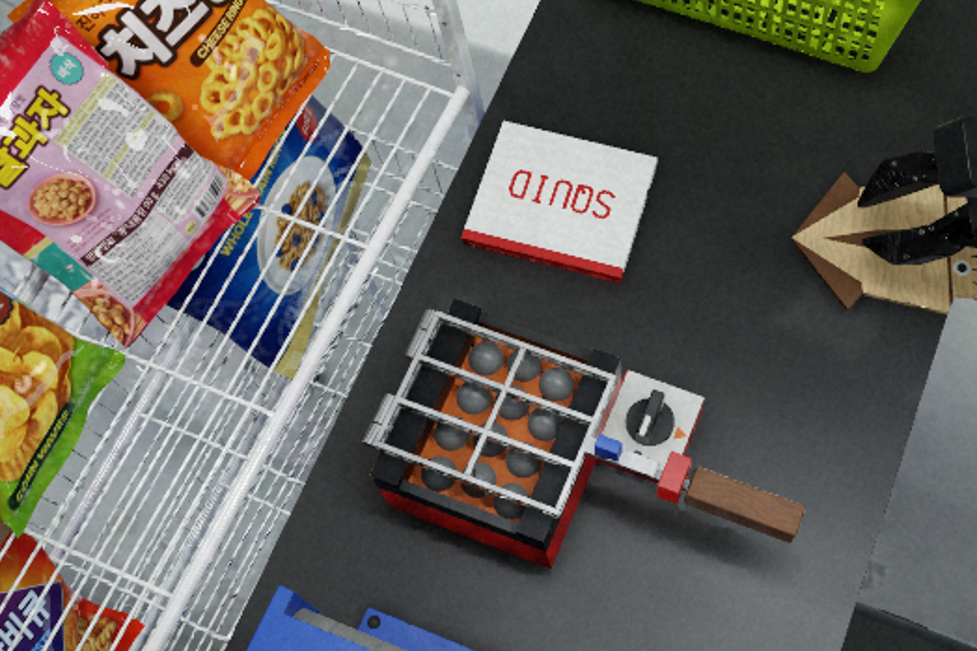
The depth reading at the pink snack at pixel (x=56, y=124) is 38.4 in.
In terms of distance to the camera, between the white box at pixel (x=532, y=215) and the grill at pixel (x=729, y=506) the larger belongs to the white box.
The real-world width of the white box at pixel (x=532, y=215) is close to 5.5 in.
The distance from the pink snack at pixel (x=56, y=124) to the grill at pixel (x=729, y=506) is 22.7 in.
